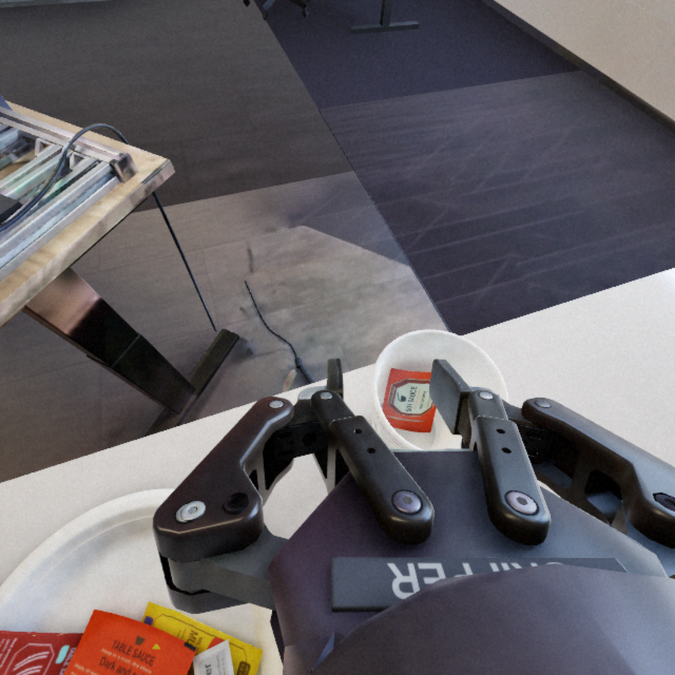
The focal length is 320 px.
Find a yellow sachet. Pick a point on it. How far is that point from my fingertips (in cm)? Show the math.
Where the fingertips would meet: pixel (385, 373), depth ≈ 17.2 cm
Yellow sachet: pixel (181, 627), depth ≈ 22.9 cm
Ahead = object depth - fingertip depth = 22.9 - 17.2 = 5.7 cm
Right of the fingertips ≈ -13.7 cm
Down from the fingertips ≈ 18.9 cm
Distance = √(ahead² + right² + down²) = √(5.7² + (-13.7)² + 18.9²) = 24.0 cm
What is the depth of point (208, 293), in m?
1.420
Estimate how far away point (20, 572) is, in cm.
22.8
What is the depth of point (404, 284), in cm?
148.6
